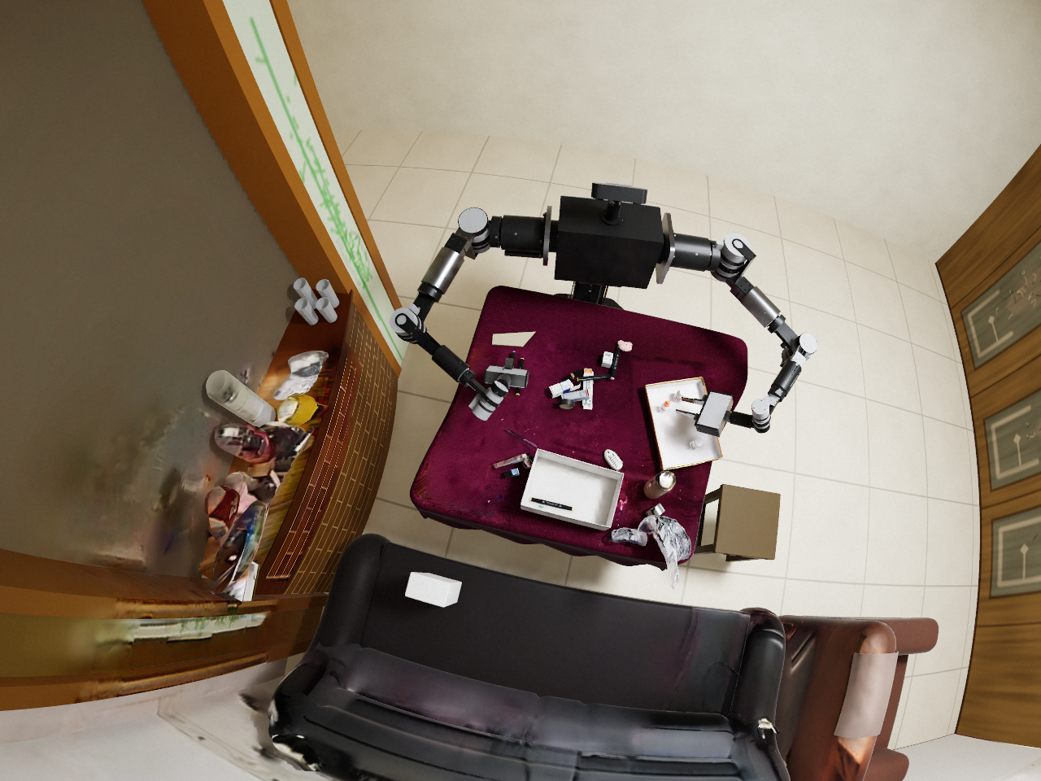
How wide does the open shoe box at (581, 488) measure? 0.20 metres
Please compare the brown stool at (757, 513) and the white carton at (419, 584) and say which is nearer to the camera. the white carton
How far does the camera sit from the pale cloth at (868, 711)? 0.98 metres
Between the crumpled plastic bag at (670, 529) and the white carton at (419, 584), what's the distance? 0.85 metres
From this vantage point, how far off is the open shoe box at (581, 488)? 1.49 metres
